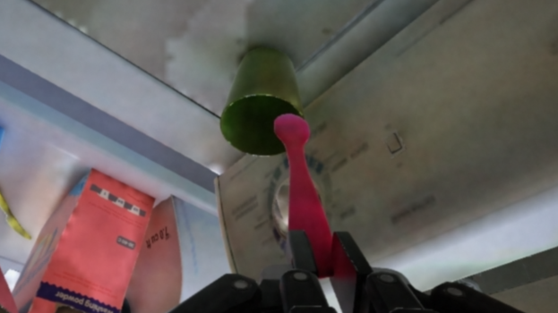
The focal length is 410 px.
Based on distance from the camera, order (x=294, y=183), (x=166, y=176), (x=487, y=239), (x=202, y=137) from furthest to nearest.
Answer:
(x=166, y=176)
(x=202, y=137)
(x=487, y=239)
(x=294, y=183)

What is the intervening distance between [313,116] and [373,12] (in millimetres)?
112

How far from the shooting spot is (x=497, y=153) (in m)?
0.291

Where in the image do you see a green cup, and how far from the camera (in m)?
(266,76), 0.349 m

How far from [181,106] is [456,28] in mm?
285

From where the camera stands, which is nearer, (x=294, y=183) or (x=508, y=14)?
(x=294, y=183)

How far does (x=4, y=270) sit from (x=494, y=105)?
0.897 m

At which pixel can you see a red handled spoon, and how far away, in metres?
(316,223), 0.188 metres

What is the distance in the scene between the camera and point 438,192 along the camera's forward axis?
316 millimetres

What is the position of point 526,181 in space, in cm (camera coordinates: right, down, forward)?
(16.4, 1.7, 27.9)

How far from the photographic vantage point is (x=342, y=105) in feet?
1.281

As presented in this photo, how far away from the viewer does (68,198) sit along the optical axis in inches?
22.47

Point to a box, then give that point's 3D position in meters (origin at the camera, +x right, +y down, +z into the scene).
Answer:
(91, 261), at (-0.228, 0.128, 0.482)

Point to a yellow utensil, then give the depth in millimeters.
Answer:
(18, 229), 666 millimeters

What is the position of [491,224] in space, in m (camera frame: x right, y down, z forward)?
(0.150, 0.049, 0.296)

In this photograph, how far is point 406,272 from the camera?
349 mm

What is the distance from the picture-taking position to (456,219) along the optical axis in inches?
12.09

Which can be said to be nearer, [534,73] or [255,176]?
[534,73]

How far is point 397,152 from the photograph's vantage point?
0.340m

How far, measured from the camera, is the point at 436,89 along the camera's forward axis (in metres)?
0.325

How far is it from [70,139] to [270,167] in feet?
0.861
